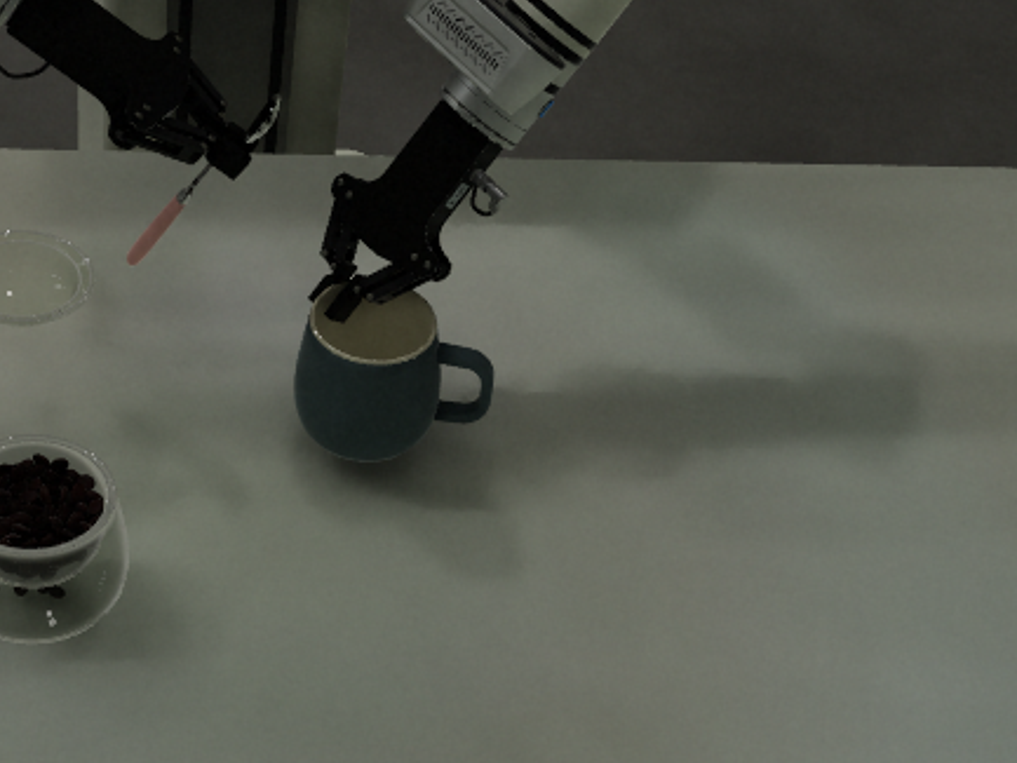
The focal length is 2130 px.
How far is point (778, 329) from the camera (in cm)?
150.5
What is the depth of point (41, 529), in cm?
118.9
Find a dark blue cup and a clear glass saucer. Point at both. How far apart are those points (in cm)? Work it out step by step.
Dark blue cup: pixel (395, 386), depth ≈ 128.1 cm
Clear glass saucer: pixel (34, 264), depth ≈ 141.4 cm
Offset across the image ≈ 26.8 cm
Depth offset = 141.4 − 128.1 = 13.3 cm
Straight-line distance = √(offset across the image² + depth offset²) = √(26.8² + 13.3²) = 29.9 cm
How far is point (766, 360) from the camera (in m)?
1.48
